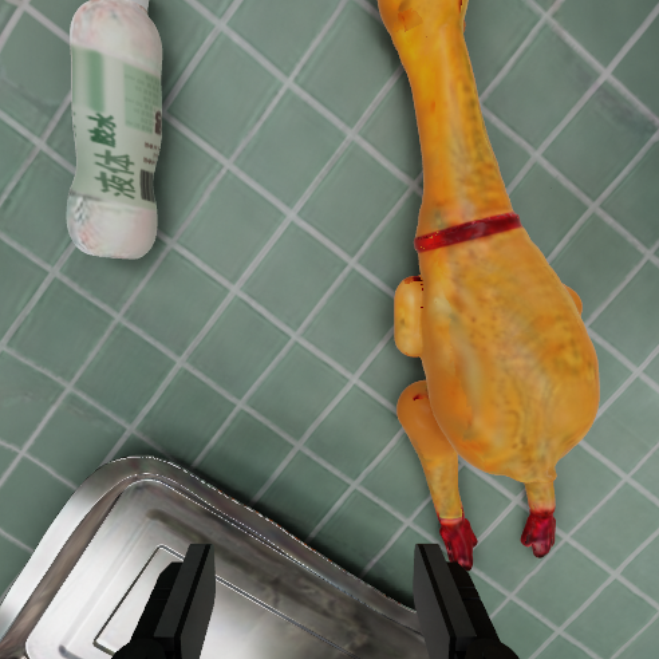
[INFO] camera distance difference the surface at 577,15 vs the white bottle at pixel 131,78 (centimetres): 3.2
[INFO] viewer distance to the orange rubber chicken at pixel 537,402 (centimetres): 18.5
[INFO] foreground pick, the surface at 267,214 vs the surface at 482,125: surface at 482,125
